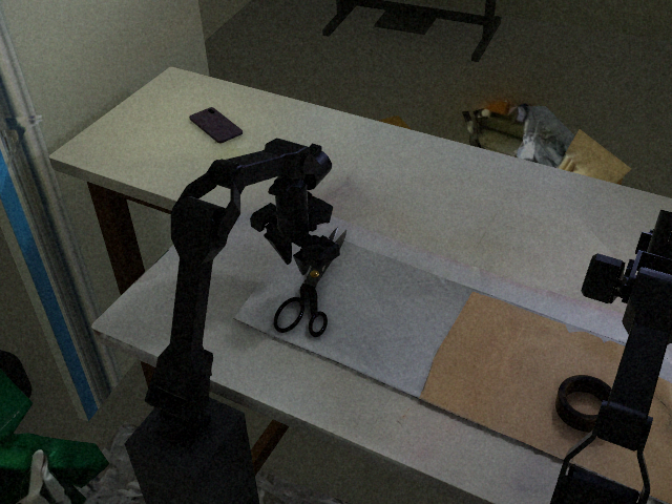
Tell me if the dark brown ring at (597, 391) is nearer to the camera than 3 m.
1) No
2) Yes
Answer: 2
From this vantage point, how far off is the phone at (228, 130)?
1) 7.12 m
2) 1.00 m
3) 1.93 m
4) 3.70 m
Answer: 3
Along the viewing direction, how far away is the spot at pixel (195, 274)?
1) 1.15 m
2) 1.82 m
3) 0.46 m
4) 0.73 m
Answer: 1
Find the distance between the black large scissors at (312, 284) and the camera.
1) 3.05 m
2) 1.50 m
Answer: 2
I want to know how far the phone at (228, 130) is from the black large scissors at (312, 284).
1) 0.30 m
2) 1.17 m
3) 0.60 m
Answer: 3
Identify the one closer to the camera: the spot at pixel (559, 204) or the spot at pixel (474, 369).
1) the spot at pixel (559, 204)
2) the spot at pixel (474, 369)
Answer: 2
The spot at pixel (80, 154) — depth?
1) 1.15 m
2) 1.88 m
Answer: 2
